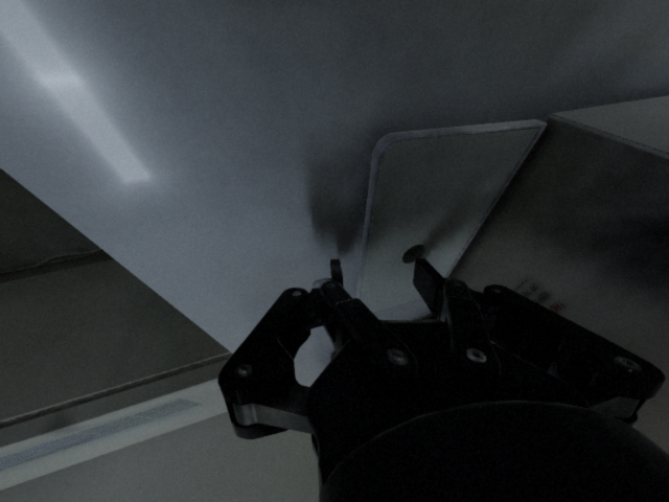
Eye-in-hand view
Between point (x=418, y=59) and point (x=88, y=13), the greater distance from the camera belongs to point (x=418, y=59).
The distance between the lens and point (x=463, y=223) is 15.6 centimetres.
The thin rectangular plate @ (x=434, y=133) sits 10.0 centimetres from the camera.
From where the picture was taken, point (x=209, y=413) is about 89.2 centimetres away.
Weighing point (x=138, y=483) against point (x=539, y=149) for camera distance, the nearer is point (x=539, y=149).
